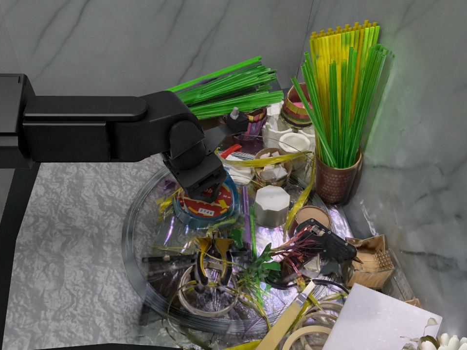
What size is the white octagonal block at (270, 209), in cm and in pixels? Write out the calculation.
True size ≈ 6.8 cm
Endpoints: (267, 226), (275, 186)
Size in the image = √((275 − 267)² + (226 − 186)²) = 41 px
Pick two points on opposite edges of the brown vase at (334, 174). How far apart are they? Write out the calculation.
True size ≈ 6.1 cm
Endpoints: (315, 175), (354, 174)
Size in the image = √((354 − 315)² + (175 − 174)²) = 39 px
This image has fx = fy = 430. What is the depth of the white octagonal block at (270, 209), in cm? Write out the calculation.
Depth = focal length × true size / size in the image = 430 × 6.8 / 41 = 71.3 cm
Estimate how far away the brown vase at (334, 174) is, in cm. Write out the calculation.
Depth = focal length × true size / size in the image = 430 × 6.1 / 39 = 67.3 cm
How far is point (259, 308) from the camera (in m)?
0.60
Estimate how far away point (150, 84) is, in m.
0.94
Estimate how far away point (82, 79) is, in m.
0.92
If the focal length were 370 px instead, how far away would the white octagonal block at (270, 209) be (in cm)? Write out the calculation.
Depth = focal length × true size / size in the image = 370 × 6.8 / 41 = 61.4 cm
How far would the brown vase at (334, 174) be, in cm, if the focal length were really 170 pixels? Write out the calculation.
Depth = focal length × true size / size in the image = 170 × 6.1 / 39 = 26.6 cm
